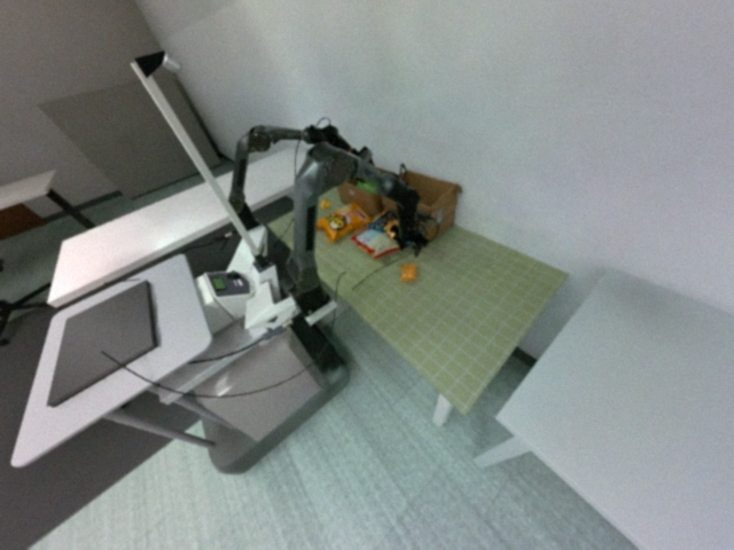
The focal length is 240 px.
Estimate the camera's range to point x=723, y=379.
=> ~47.2 cm
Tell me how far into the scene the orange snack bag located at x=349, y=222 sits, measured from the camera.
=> ~108.5 cm
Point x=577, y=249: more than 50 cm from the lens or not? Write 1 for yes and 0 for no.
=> 1
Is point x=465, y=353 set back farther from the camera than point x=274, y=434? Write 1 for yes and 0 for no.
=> 0
